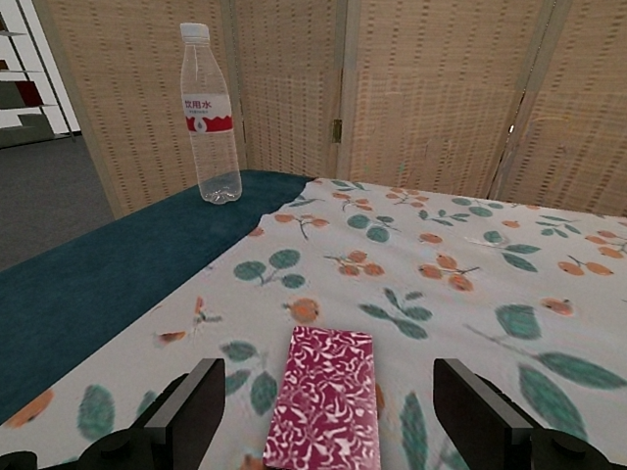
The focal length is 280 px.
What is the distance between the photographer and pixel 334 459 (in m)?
0.14

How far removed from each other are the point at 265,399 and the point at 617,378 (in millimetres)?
228

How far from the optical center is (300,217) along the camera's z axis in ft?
1.25

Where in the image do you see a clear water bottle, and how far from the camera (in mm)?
(210,112), 351 mm

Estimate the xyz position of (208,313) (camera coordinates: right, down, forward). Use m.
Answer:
(-0.086, 0.065, 0.227)

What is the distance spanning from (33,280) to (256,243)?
0.21 meters

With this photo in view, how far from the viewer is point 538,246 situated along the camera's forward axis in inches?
12.66

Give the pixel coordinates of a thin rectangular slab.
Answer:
(324,392)

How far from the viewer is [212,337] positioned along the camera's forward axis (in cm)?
20.6

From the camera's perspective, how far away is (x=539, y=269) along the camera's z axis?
0.926ft

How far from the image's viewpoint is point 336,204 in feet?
1.39

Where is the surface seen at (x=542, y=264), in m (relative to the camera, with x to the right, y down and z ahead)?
(0.239, 0.031, 0.290)

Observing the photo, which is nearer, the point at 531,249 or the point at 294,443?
the point at 294,443

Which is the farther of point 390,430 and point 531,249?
point 531,249

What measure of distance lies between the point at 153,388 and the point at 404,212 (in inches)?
13.61

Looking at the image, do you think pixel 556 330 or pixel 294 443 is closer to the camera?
pixel 294 443

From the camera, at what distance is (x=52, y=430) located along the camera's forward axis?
15.2 centimetres

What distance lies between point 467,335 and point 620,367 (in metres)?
0.10

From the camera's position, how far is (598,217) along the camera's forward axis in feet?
1.27
